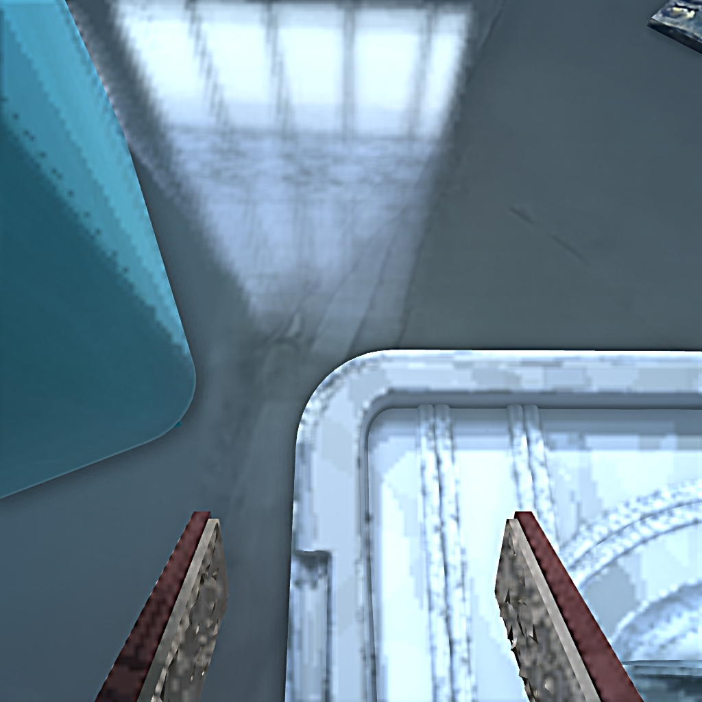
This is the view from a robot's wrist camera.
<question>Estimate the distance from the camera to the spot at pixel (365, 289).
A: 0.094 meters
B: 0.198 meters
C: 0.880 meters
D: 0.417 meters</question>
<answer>B</answer>
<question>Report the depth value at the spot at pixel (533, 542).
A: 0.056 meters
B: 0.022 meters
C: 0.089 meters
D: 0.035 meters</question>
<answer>C</answer>
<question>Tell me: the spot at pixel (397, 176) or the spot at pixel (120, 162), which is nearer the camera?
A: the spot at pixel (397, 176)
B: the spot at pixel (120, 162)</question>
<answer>B</answer>
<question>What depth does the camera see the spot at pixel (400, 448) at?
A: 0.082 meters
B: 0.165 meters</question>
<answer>B</answer>
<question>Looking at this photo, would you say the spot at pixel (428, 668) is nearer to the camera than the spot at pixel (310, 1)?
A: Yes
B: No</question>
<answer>A</answer>
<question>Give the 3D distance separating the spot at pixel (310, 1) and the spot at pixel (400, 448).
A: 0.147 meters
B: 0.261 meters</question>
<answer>B</answer>
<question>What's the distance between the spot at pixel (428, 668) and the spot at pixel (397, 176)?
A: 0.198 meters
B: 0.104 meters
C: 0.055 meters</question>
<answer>A</answer>
